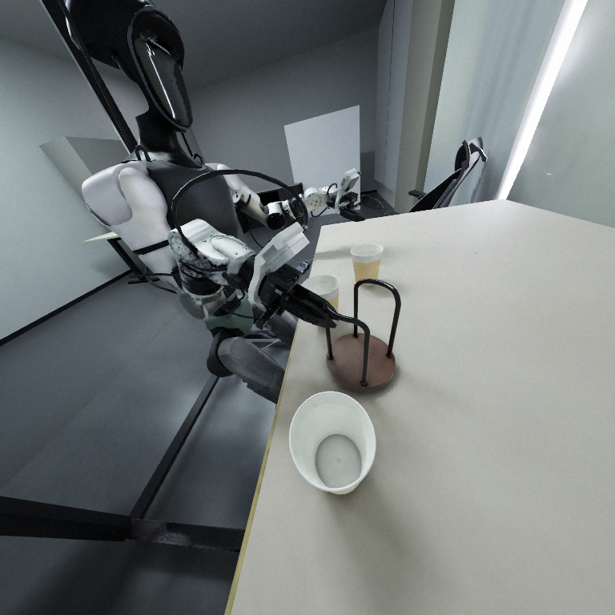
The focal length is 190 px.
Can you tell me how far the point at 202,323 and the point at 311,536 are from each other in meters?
1.968

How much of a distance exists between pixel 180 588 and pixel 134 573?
19.7 centimetres

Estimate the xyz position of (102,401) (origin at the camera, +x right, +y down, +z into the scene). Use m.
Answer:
(-1.420, 0.653, 1.308)

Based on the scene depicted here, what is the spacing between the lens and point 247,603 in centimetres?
15.1

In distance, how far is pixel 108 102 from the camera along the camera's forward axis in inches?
10.76

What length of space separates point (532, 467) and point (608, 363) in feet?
0.642

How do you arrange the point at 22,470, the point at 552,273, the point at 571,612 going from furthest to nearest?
the point at 22,470 > the point at 552,273 > the point at 571,612

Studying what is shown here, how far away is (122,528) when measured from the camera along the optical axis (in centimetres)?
66.1

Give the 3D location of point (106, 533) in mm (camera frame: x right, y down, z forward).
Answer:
(-668, 751, 625)

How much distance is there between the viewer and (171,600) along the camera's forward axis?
61.7 cm

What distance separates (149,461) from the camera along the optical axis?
0.957 metres

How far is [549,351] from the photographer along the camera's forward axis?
263 mm

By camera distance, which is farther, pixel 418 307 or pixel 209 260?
pixel 418 307

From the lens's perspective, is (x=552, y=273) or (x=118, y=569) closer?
(x=552, y=273)

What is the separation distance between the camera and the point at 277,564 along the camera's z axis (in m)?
0.163

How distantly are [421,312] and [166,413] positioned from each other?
1478 millimetres

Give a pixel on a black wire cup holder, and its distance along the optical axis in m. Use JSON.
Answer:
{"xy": [352, 351], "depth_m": 0.307}

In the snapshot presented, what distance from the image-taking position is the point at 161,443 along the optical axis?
1.017 metres
